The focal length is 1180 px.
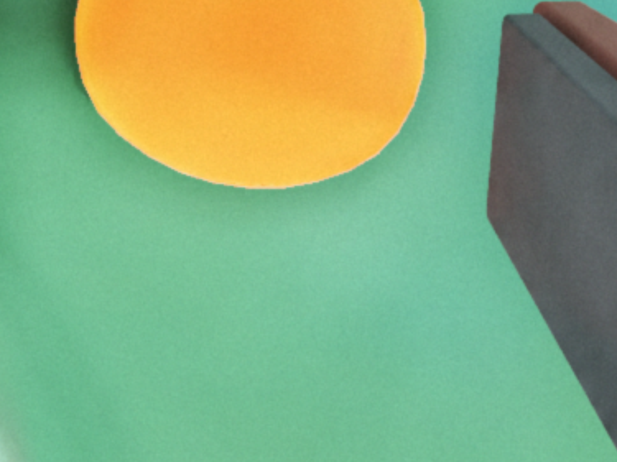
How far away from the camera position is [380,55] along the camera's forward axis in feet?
0.433

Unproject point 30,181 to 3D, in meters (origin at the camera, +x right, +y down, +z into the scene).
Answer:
(-0.033, -0.006, 0.140)

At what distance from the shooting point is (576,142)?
0.085 m

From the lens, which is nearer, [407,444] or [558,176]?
[558,176]

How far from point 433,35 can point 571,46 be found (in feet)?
0.145

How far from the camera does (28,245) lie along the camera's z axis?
0.470 ft

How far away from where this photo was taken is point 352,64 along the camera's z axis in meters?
0.132

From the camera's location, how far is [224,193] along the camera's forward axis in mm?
143

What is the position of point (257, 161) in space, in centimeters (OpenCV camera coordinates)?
(-0.6, -0.8, 13.5)

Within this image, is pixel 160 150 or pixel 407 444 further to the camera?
pixel 407 444

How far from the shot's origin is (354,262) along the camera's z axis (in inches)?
5.81

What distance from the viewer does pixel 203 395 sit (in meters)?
0.153

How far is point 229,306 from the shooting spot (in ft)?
0.488

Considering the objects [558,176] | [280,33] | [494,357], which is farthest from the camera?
[494,357]

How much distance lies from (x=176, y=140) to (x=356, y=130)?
20mm

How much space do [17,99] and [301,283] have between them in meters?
0.042
